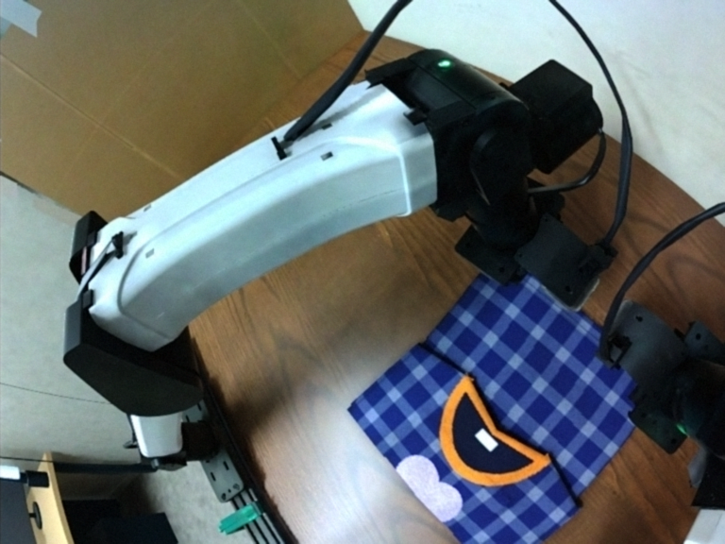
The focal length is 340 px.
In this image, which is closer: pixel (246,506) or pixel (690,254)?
pixel (690,254)
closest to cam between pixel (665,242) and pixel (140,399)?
pixel (665,242)
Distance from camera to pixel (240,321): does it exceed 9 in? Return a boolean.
true
